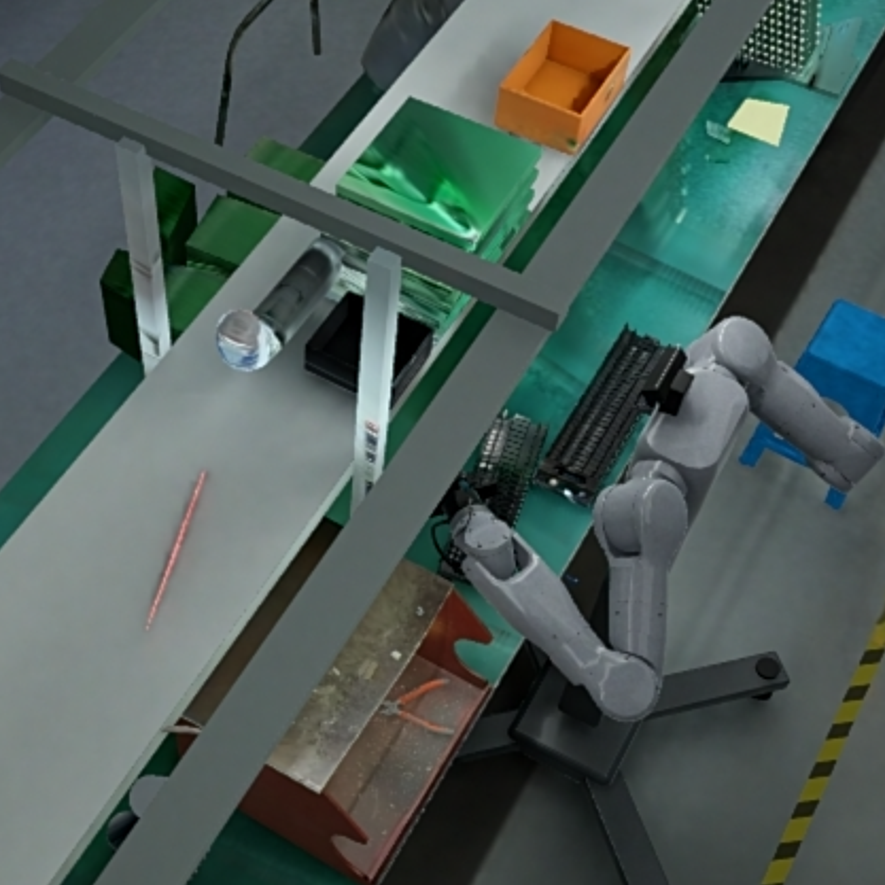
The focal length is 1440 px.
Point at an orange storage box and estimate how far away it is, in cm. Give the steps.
Position in the image: (561, 119)
Endpoints: (513, 67), (611, 105)
Size in pixels = √((611 - 513)² + (105 - 67)²) = 105 px
Actual size ≈ 22.4 cm
Depth = focal length × actual size / size in pixels = 1440 × 22.4 / 105 = 307.2 cm
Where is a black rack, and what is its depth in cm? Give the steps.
Position in the image: (591, 457)
Endpoints: (580, 397), (632, 427)
Size in pixels = √((632 - 580)² + (427 - 397)²) = 60 px
Actual size ≈ 12.6 cm
Depth = focal length × actual size / size in pixels = 1440 × 12.6 / 60 = 302.4 cm
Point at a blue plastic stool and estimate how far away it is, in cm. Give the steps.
Position in the image: (854, 338)
Endpoints: (836, 403), (879, 316)
Size in pixels = √((879 - 836)² + (403 - 316)²) = 97 px
Actual size ≈ 24.3 cm
Depth = focal length × actual size / size in pixels = 1440 × 24.3 / 97 = 360.7 cm
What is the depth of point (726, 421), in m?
2.40
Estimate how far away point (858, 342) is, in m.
3.56
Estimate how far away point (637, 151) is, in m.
2.21
